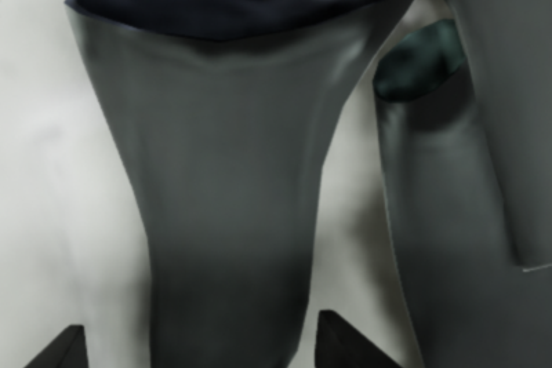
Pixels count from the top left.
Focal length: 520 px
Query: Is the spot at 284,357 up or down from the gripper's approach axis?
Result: Down.
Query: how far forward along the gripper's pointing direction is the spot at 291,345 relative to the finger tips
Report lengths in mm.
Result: 6 mm.
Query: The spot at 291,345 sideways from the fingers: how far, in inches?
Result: 0.8 in right.
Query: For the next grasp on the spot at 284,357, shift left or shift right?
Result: Right.
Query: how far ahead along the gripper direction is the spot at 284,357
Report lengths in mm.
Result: 7 mm.
